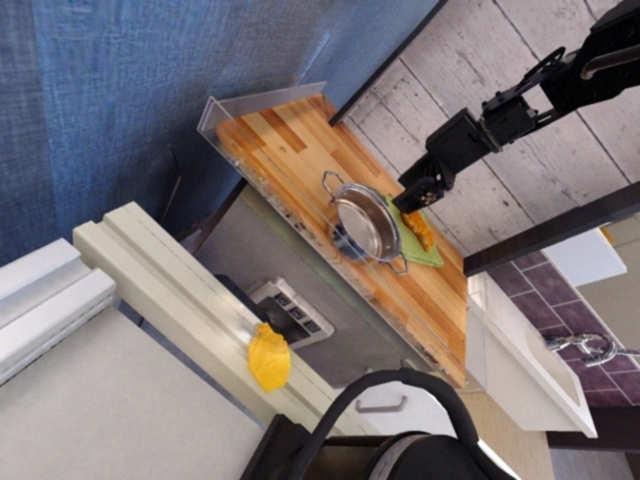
**Where along the depth axis is the silver metal pot @ (x=371, y=231), counting from the camera?**
34.5 cm

**How much distance separates the camera from the spot at (x=435, y=99)?**
38.4 cm

**Between the spot at (x=338, y=343) and the silver metal pot @ (x=371, y=231), what's the distance?**
18.3 cm

**Which of the spot at (x=19, y=287) and the spot at (x=502, y=475) is at the front, depth-wise?**
The spot at (x=502, y=475)

**Out of the spot at (x=462, y=462) and the spot at (x=338, y=343), which is closer in?**
The spot at (x=462, y=462)

**Could you estimate how far the spot at (x=387, y=167) is from the camera?**
46.4 cm

**What's the distance to the spot at (x=162, y=476) from the camera position?**
16.3 cm

